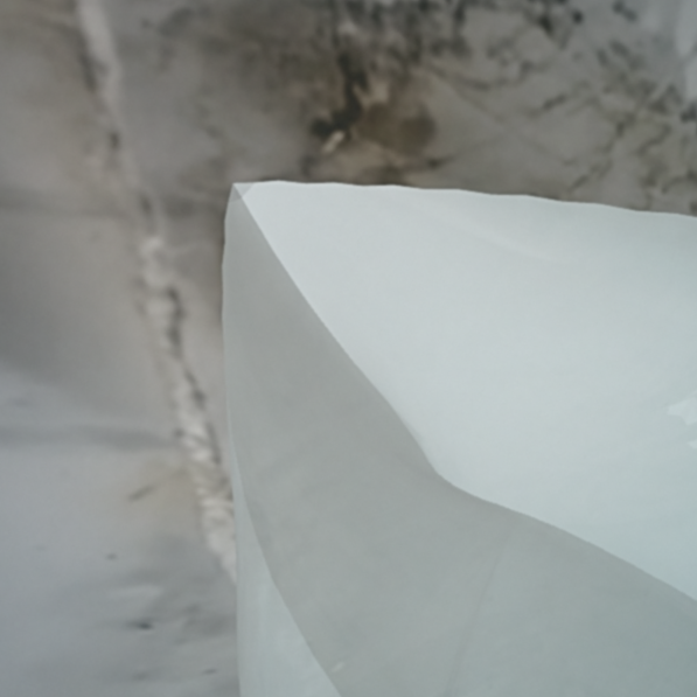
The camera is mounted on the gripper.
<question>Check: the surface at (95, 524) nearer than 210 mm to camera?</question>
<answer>Yep.</answer>
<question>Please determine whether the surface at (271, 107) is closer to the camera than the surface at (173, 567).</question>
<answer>Yep.</answer>
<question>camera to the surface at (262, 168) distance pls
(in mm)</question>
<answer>Roughly 118 mm.</answer>
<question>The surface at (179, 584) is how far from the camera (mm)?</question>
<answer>Roughly 150 mm.</answer>
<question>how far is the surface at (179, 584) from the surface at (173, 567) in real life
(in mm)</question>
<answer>Roughly 4 mm.</answer>
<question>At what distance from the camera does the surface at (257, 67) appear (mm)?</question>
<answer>Roughly 111 mm.</answer>
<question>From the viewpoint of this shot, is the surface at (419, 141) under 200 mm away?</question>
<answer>Yep.</answer>
